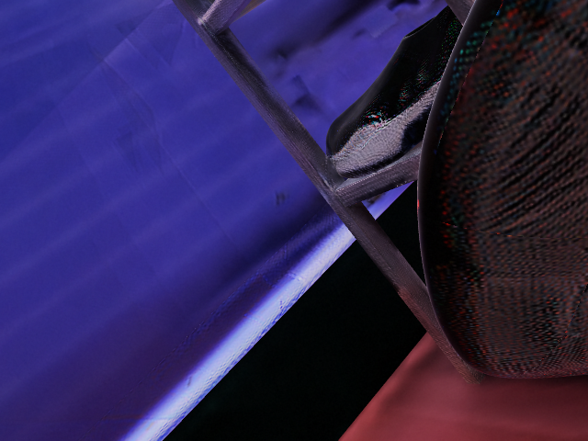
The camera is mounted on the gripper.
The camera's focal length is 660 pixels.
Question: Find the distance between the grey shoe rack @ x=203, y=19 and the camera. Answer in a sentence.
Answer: The distance from the camera to the grey shoe rack @ x=203, y=19 comes out to 19.0 in.

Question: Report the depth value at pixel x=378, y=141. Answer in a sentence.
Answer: From the lens, pixel x=378, y=141 is about 17.7 in away.

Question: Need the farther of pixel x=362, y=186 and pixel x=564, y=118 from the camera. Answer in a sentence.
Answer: Between pixel x=362, y=186 and pixel x=564, y=118, the more distant from the lens is pixel x=362, y=186.

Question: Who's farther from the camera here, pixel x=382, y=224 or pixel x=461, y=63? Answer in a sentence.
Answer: Of pixel x=382, y=224 and pixel x=461, y=63, the more remote from the camera is pixel x=382, y=224.

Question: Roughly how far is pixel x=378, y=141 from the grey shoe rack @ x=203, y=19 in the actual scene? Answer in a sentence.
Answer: The grey shoe rack @ x=203, y=19 lies at a distance from pixel x=378, y=141 of about 6.3 in.

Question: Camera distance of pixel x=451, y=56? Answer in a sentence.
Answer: The photo places pixel x=451, y=56 at a depth of 6.3 in.

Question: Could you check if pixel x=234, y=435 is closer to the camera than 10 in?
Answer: Nope

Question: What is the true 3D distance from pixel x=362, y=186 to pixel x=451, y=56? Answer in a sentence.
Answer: The Euclidean distance from pixel x=362, y=186 to pixel x=451, y=56 measures 12.8 in.

